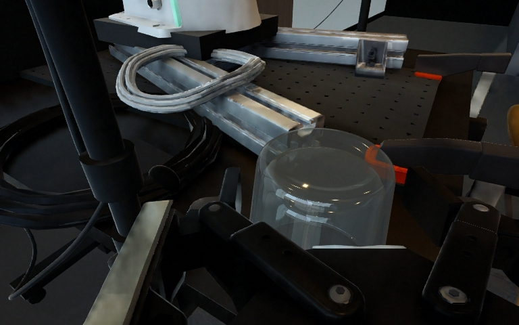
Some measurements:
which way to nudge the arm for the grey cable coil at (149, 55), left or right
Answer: Left
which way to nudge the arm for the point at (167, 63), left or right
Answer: Left
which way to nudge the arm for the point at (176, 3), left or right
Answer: Left
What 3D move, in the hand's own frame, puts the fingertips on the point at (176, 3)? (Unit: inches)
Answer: Left by 5.1 inches; up by 3.9 inches; forward by 9.4 inches
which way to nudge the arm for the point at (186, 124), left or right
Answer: Left
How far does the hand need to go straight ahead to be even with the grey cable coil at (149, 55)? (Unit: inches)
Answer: 8.0 inches
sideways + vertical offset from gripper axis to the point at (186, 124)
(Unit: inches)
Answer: Left by 4.4 inches; down by 0.8 inches
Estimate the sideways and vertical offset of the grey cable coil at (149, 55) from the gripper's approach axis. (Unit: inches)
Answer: Left by 6.2 inches; up by 1.8 inches
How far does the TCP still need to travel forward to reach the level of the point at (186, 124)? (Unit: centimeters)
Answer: 15.5 centimeters
